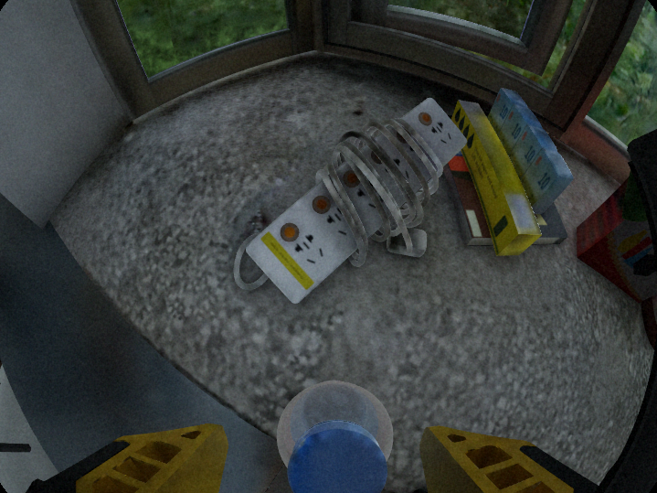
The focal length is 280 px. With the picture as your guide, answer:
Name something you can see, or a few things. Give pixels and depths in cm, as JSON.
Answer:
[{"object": "yellow long box", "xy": [513, 201], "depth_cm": 28.2}, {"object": "white power strip", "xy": [342, 195], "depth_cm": 27.7}]

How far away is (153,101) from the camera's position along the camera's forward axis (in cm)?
50.5

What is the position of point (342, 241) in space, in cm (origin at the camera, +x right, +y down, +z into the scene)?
(1.4, -0.5, 29.3)

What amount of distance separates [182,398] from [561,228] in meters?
0.57

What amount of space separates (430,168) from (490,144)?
130 millimetres

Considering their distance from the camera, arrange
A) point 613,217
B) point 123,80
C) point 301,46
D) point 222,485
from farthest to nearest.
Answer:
point 301,46
point 123,80
point 613,217
point 222,485

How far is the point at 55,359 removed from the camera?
0.848 ft

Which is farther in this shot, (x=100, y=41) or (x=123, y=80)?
(x=123, y=80)

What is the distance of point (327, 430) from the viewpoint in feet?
0.24

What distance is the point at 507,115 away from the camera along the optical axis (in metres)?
0.35

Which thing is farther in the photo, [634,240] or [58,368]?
[58,368]

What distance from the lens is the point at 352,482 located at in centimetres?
6.3

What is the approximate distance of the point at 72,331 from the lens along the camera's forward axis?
28.2 centimetres

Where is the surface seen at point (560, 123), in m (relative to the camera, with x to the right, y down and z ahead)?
(0.444, -0.236, 0.365)

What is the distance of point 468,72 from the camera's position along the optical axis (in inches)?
15.93

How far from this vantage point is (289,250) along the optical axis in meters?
0.28

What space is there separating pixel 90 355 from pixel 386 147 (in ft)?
1.59

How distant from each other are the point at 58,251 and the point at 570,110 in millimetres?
989
